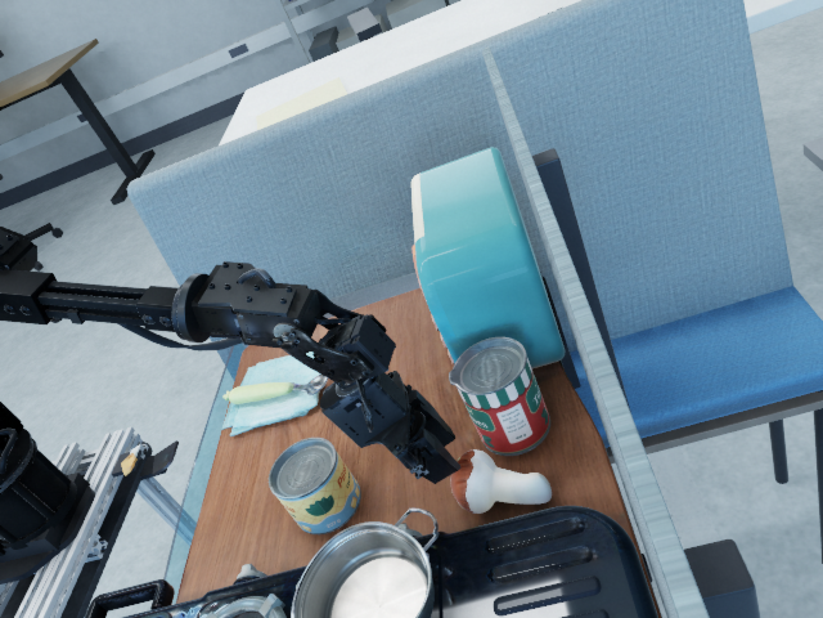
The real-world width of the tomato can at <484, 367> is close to 6.4 cm.
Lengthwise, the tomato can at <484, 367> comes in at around 10.4 cm.
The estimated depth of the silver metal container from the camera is 49.3 cm.
